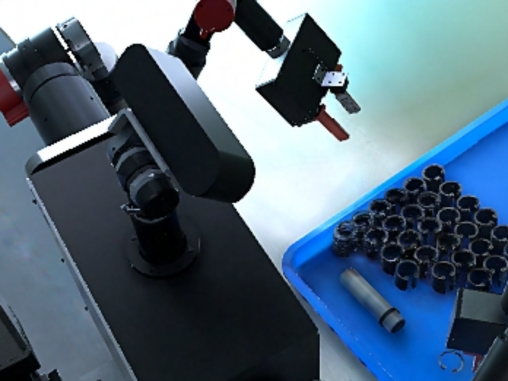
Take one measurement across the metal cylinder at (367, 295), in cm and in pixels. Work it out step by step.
Physical size ≈ 12.6 cm
Edges: (343, 271), (399, 328)
Size in pixels = √((399 − 343)² + (328 − 271)²) = 80 px
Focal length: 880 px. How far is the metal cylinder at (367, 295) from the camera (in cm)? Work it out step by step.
Distance from the camera = focal length × physical size ÷ size in pixels = 880 × 12.6 ÷ 80 = 138.6 cm
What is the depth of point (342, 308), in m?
1.347
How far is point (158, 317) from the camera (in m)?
0.777
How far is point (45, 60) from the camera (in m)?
1.038
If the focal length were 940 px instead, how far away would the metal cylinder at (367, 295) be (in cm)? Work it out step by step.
Distance from the camera = focal length × physical size ÷ size in pixels = 940 × 12.6 ÷ 80 = 148.1 cm
